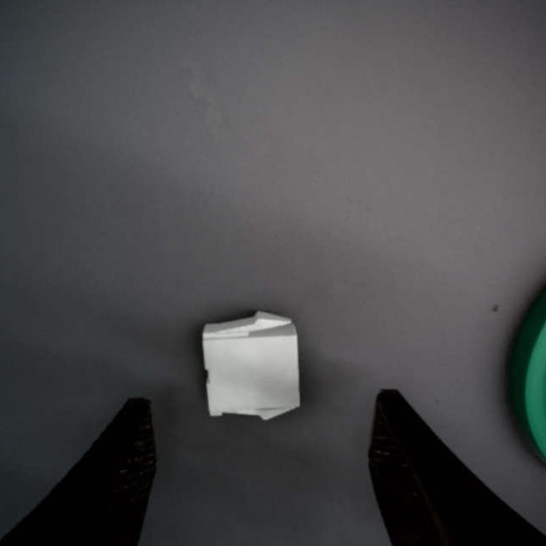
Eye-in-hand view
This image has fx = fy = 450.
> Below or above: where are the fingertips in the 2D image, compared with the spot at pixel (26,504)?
Above
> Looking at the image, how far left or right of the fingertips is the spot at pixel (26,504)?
7.8 centimetres left
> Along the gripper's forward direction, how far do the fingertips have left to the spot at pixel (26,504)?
1.2 centimetres
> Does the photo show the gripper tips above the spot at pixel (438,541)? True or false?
True
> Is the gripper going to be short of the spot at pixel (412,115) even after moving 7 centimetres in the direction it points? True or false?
False
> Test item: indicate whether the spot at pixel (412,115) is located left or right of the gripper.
Right
